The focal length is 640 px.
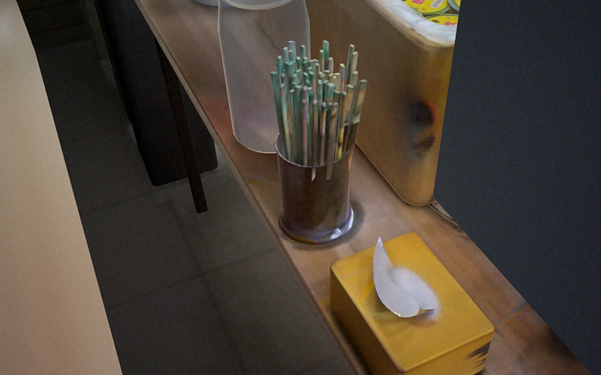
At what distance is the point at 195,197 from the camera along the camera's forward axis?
6.076 ft

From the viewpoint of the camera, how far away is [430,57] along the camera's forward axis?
2.232 feet

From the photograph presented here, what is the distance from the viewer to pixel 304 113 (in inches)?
25.73

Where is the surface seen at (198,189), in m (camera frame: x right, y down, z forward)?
(-0.293, 0.006, 1.837)

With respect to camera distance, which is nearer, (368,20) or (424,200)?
(368,20)

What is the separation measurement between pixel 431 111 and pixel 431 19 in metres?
0.24

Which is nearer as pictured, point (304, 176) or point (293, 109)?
point (293, 109)

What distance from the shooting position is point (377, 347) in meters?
0.62

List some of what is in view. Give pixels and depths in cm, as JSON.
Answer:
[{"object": "yellow tissue box", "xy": [391, 312], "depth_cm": 62.8}, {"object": "thin wrapped sticks", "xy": [327, 127], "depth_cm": 67.7}]

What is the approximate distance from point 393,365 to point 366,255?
132 millimetres

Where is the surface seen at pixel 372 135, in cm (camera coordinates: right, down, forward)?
(9.8, -7.1, 86.5)

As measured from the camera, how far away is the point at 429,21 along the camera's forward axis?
2.292 feet

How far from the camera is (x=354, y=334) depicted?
671 mm

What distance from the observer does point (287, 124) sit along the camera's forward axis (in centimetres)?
69.5

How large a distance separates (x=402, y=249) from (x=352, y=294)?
0.08 metres

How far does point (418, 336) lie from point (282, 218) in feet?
0.89

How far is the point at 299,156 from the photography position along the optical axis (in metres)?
0.72

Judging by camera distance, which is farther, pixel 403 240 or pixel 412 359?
pixel 403 240
